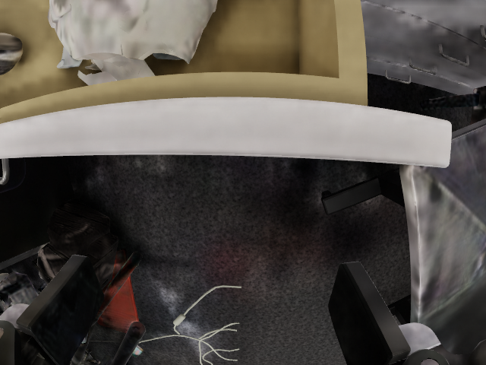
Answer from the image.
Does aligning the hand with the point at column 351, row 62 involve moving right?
yes
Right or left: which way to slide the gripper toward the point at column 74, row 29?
left
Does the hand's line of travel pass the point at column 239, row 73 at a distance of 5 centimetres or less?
no
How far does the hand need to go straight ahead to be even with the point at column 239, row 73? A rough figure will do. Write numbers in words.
three centimetres
